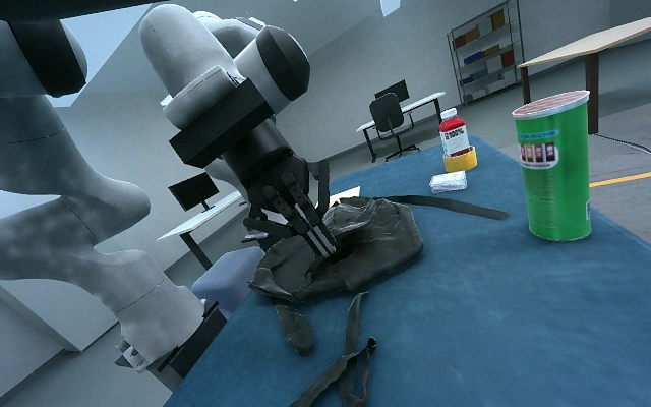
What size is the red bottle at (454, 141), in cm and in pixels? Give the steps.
True size: about 11.8 cm
Opposite edges: (449, 117), (458, 155)
Size in the image = sqrt((458 - 449)^2 + (155 - 117)^2) = 39 px
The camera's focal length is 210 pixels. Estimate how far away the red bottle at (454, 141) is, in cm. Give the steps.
Distance from the camera = focal length * true size / size in the image = 210 * 11.8 / 39 = 63.5 cm
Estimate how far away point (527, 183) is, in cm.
32.1
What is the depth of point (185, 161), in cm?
18.3
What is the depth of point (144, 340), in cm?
45.4
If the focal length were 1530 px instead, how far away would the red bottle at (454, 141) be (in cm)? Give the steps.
Distance from the camera = focal length * true size / size in the image = 1530 * 11.8 / 39 = 462.9 cm
